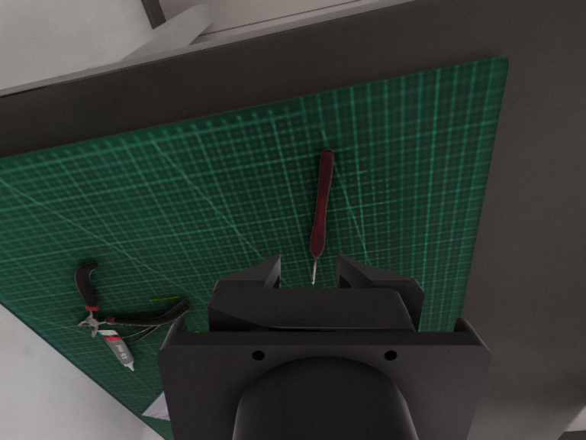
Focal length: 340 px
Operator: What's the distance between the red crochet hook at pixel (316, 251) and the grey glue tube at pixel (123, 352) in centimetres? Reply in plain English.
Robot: Somewhere around 26.0 centimeters.
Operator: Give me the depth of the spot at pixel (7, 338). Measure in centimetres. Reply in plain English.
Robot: Roughly 34.1 centimeters.
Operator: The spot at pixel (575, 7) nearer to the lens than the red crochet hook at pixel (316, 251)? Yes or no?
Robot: Yes.
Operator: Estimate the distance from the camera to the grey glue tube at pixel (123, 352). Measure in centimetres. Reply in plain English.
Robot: It's about 37.4 centimeters away.
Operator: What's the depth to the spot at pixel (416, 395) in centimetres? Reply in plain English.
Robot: Close to 10.9 centimeters.
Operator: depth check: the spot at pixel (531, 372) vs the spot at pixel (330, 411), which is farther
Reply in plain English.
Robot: The spot at pixel (531, 372) is the more distant one.
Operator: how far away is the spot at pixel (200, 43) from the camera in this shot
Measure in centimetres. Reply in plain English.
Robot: It's roughly 21.1 centimeters from the lens.
